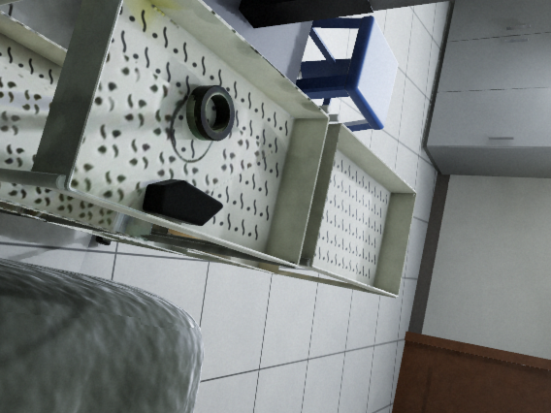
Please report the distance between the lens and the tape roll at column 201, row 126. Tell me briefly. About 52.0 cm from the camera.
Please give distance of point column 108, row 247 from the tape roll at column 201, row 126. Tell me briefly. ~100.1 cm
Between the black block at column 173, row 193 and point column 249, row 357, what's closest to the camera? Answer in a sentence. It's the black block at column 173, row 193.
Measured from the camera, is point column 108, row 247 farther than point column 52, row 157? yes
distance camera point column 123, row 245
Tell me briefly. Maybe 147.6 cm.
